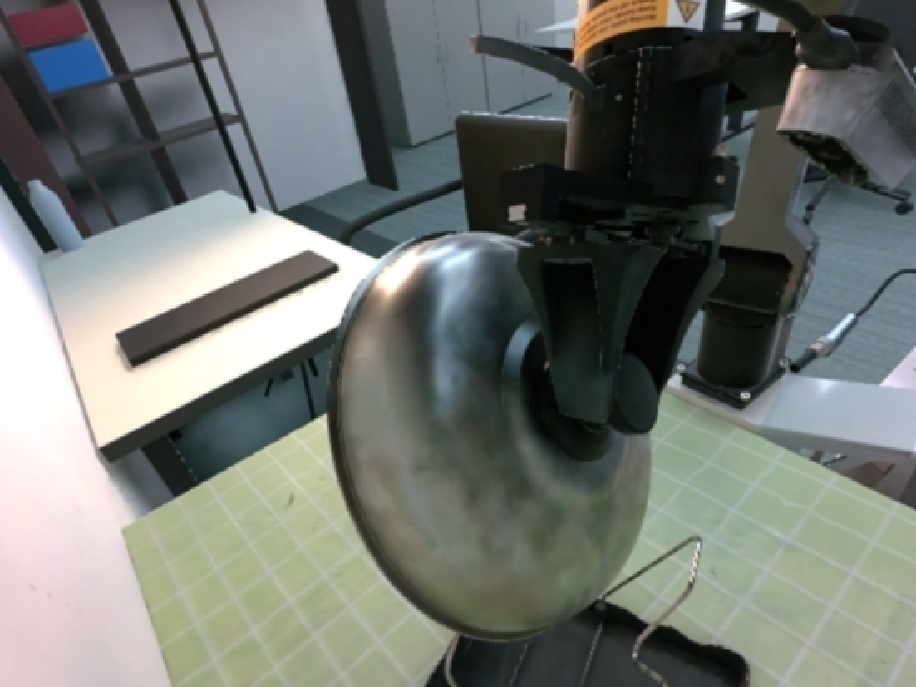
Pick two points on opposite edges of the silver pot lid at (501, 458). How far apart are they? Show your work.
Actual span ≈ 18.4 cm
Opposite edges: (351, 296), (614, 579)
Span in the image = √((614 − 351)² + (579 − 296)²) = 386 px
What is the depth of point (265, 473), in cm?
66.1
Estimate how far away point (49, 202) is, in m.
1.511
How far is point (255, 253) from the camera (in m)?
1.282
